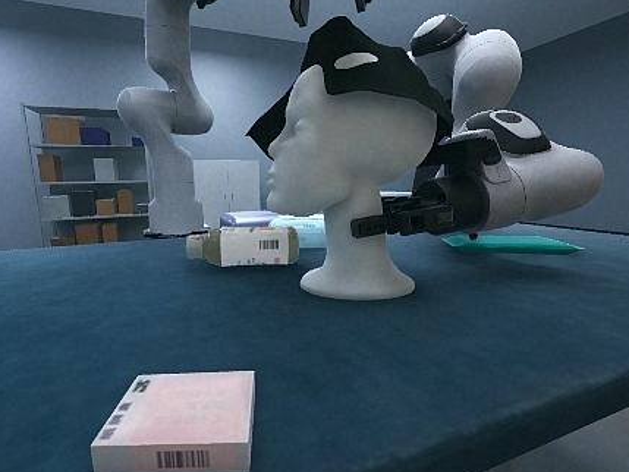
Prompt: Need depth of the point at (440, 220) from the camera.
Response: Approximately 13.4 inches

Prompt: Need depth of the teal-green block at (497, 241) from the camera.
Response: Approximately 23.6 inches

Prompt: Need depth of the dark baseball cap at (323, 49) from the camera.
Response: Approximately 12.3 inches

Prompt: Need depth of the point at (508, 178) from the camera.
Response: Approximately 15.1 inches

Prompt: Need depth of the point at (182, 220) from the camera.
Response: Approximately 30.3 inches

